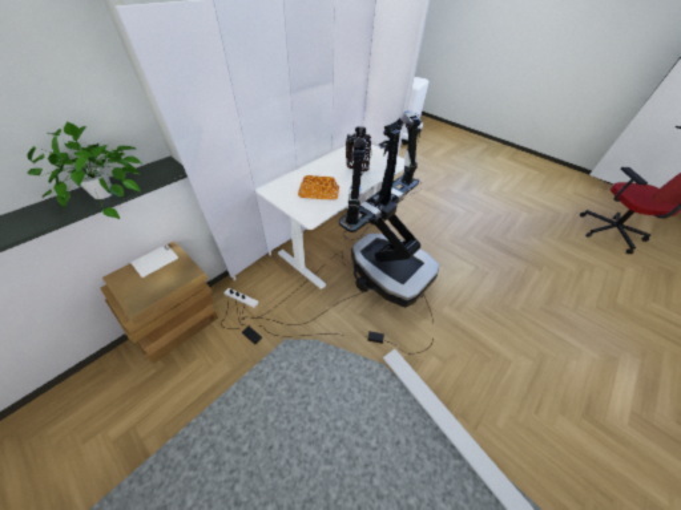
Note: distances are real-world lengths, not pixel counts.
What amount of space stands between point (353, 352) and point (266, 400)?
25.86 inches

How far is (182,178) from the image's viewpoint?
173.5 cm

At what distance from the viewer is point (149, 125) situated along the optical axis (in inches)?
66.65

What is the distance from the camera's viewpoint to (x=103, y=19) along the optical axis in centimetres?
133.2

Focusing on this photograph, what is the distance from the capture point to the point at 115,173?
59.36 inches

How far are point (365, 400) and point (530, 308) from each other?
1.61 meters

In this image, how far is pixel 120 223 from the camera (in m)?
1.63

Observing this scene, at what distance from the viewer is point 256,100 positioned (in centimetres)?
174.7

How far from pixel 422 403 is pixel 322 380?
665mm

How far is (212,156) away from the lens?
1721mm

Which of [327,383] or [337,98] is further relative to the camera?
[337,98]

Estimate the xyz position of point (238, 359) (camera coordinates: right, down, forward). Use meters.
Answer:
(-0.719, 0.737, 2.006)

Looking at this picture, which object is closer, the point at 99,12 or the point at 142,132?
the point at 99,12

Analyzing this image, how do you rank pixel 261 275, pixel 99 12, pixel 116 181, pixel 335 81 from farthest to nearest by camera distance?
1. pixel 261 275
2. pixel 335 81
3. pixel 116 181
4. pixel 99 12

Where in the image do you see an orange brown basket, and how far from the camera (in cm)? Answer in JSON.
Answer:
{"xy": [329, 183], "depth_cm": 203.4}

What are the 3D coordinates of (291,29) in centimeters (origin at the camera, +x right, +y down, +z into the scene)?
(-28.6, -132.8, 167.3)

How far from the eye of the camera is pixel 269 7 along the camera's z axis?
4.985 ft

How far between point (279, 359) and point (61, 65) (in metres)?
1.96
